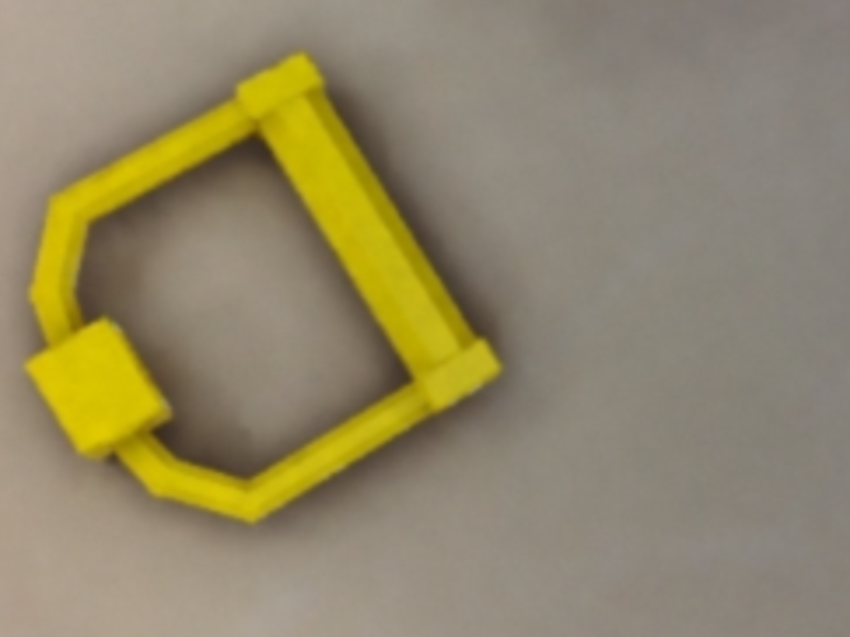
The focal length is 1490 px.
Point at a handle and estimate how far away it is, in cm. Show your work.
Position in the image: (358, 229)
Endpoints: (56, 417), (398, 212)
Span in the image = sqrt((398 - 56)^2 + (417 - 212)^2) = 399 px
Actual span ≈ 9.5 cm
Depth = focal length * actual span / span in the image = 1490 * 9.5 / 399 = 35.5 cm
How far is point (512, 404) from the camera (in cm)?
39.1
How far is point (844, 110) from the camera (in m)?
0.416
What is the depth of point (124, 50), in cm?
38.3
